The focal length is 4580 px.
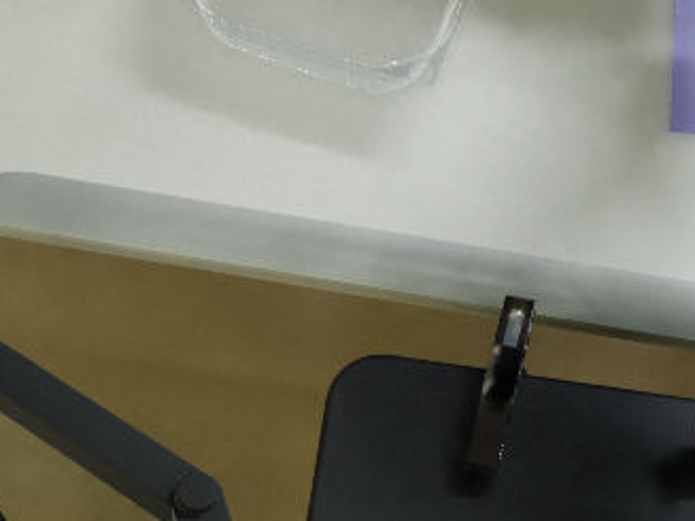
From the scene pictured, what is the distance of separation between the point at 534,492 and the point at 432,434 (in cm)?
7.1

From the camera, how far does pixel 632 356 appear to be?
361.4 centimetres

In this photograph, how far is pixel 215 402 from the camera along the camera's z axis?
11.731 feet

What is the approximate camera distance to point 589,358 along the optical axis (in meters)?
3.611

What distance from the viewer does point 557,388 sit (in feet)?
9.045

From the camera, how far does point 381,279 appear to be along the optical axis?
2832 mm

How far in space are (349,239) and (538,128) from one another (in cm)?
14.4

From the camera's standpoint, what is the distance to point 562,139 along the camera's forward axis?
2.875 meters

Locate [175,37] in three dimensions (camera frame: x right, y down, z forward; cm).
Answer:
(-10.9, -14.1, 289.4)

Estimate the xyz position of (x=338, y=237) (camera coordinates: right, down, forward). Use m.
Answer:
(-0.005, -0.014, 2.837)

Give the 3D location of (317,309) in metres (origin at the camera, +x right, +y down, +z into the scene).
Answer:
(-0.023, 0.039, 3.618)

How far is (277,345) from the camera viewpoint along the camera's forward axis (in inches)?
141.78

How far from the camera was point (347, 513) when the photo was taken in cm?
271.3

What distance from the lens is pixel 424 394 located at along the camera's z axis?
2751mm

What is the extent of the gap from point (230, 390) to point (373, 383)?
0.835 metres

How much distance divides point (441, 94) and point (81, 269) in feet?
2.600
